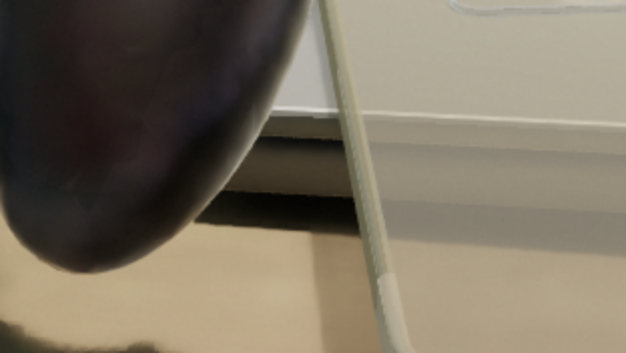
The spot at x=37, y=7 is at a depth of 18.1 centimetres.
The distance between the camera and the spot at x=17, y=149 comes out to 17.6 centimetres.
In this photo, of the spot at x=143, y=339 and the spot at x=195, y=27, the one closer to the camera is the spot at x=195, y=27.
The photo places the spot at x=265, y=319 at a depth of 27.4 centimetres.
